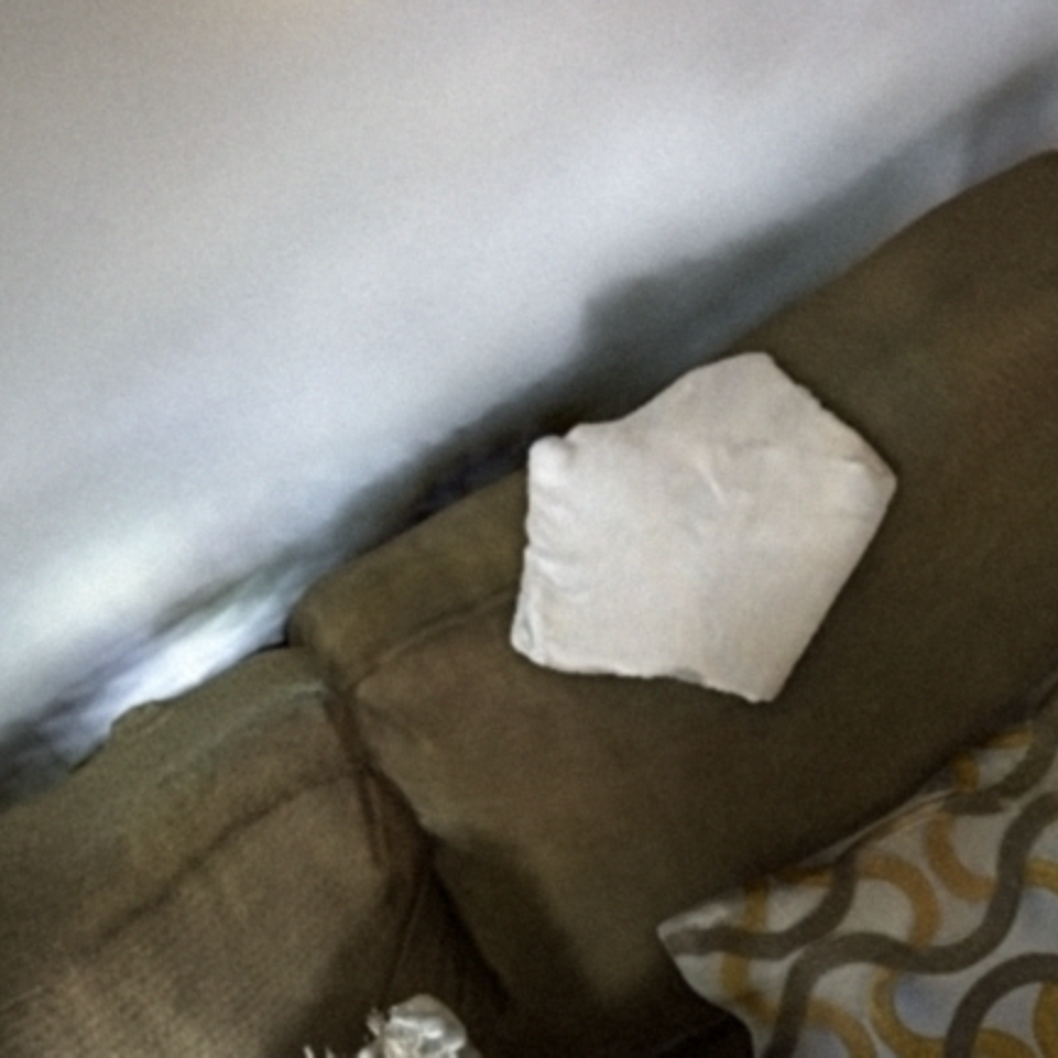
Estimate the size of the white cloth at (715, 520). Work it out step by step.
True size: about 24.0 cm
Opposite edges: (529, 489), (866, 545)
Size in pixels = sqrt((866 - 529)^2 + (545 - 489)^2) = 342 px
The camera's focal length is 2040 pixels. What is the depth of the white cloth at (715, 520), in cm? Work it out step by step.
Depth = focal length * true size / size in pixels = 2040 * 24.0 / 342 = 143.2 cm
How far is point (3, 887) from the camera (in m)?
1.350
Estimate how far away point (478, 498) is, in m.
1.459
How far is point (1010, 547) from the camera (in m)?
1.507
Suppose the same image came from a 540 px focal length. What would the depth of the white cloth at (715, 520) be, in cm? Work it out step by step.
Depth = focal length * true size / size in pixels = 540 * 24.0 / 342 = 37.9 cm
